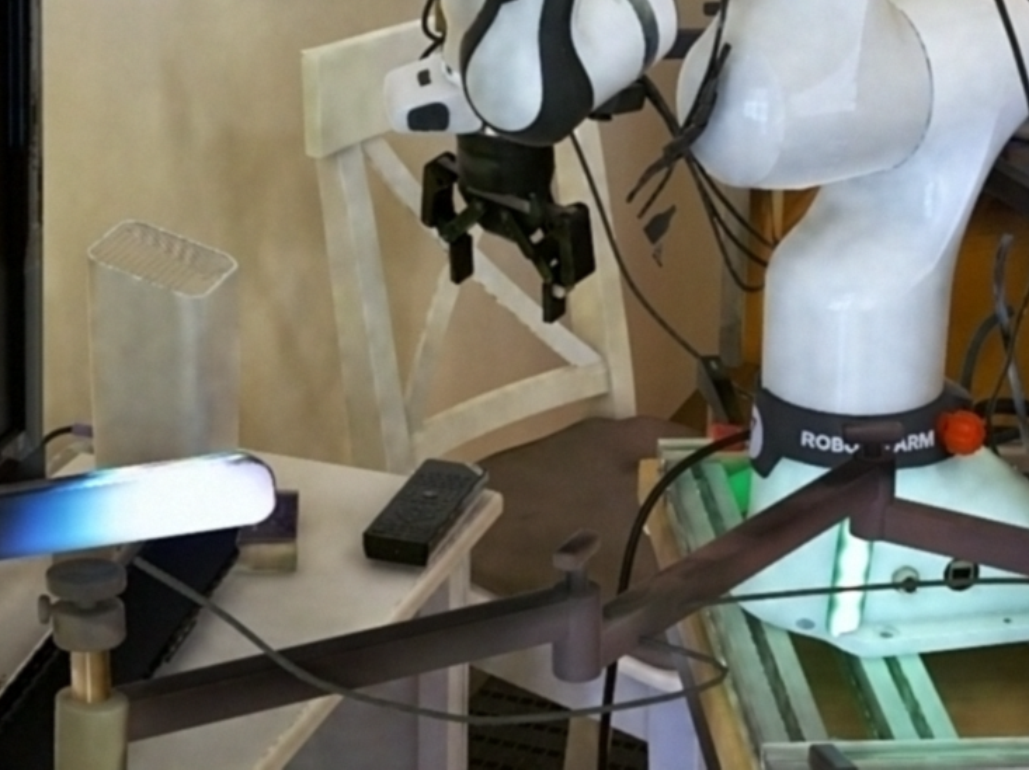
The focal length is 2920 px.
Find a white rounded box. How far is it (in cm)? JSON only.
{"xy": [188, 324], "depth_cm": 231.7}
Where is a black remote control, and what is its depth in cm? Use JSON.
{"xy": [437, 485], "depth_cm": 235.8}
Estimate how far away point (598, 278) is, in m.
2.901
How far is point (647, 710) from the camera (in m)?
2.509
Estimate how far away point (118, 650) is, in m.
2.007
